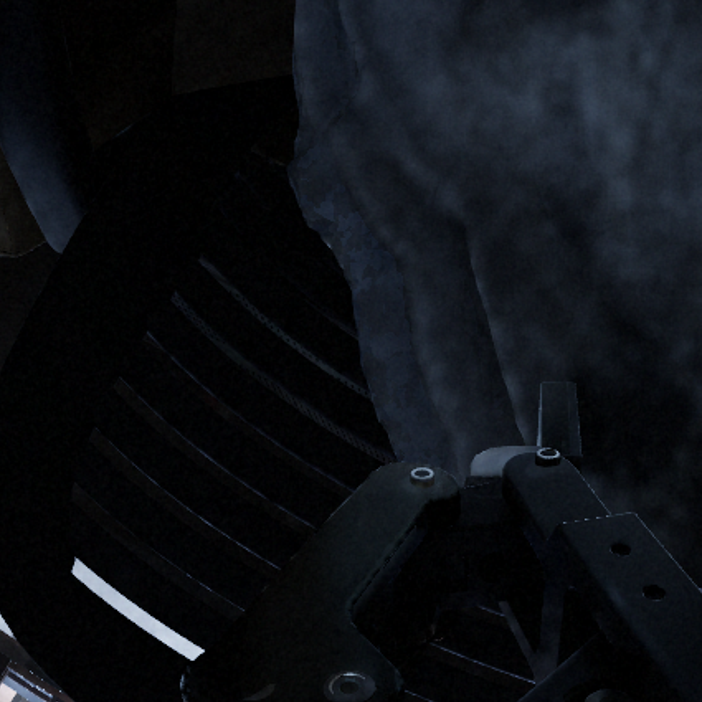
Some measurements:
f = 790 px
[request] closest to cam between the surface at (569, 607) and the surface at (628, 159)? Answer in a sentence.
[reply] Between the surface at (569, 607) and the surface at (628, 159), the one closer to the camera is the surface at (569, 607).
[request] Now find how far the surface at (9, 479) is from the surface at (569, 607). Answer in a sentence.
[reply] Measured in 3D, the distance from the surface at (569, 607) to the surface at (9, 479) is 0.290m.
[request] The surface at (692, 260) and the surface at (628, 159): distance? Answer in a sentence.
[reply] The 3D distance between the surface at (692, 260) and the surface at (628, 159) comes to 0.022m.
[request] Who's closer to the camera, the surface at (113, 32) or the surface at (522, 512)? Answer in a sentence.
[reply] Between the surface at (522, 512) and the surface at (113, 32), the nearer to the camera turns out to be the surface at (522, 512).
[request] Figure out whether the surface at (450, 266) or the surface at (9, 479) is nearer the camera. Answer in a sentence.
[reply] Comparing the surface at (9, 479) with the surface at (450, 266), the nearer to the camera is the surface at (450, 266).
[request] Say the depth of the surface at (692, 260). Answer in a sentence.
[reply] The z-distance from the camera to the surface at (692, 260) is 0.126m.
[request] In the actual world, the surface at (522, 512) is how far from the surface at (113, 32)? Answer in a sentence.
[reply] The segment joining the surface at (522, 512) and the surface at (113, 32) has a length of 0.457m.
